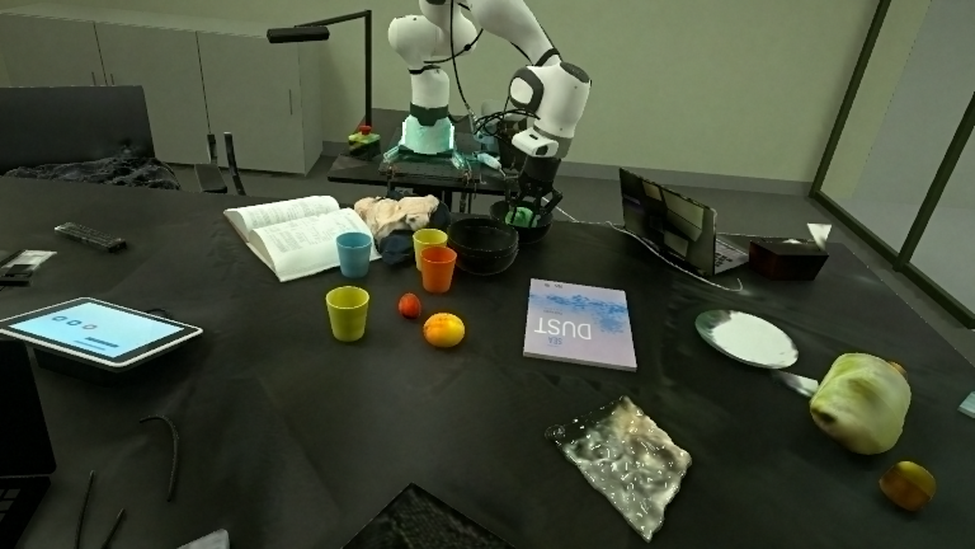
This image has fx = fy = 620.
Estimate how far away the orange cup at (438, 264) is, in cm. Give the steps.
Real size ≈ 10.5 cm
Edges: (438, 246), (438, 293)
Size in the image = 293 - 246 = 47 px
Distance from the camera = focal length × real size / size in the image = 620 × 10.5 / 47 = 138.5 cm
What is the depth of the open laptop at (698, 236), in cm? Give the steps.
Real size ≈ 35.8 cm
Edges: (620, 194), (745, 262)
Size in the image = √((745 - 620)² + (262 - 194)²) = 142 px
Distance from the camera = focal length × real size / size in the image = 620 × 35.8 / 142 = 156.3 cm
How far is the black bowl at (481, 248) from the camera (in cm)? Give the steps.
Real size ≈ 16.7 cm
Edges: (446, 234), (517, 241)
Size in the image = √((517 - 446)² + (241 - 234)²) = 71 px
Distance from the camera = focal length × real size / size in the image = 620 × 16.7 / 71 = 145.8 cm
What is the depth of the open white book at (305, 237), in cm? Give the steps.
Real size ≈ 27.6 cm
Edges: (249, 246), (367, 228)
Size in the image = √((367 - 249)² + (246 - 228)²) = 119 px
Distance from the camera = focal length × real size / size in the image = 620 × 27.6 / 119 = 143.8 cm
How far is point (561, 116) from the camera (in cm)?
125.3
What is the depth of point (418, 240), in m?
1.37
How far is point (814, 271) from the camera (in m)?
1.53
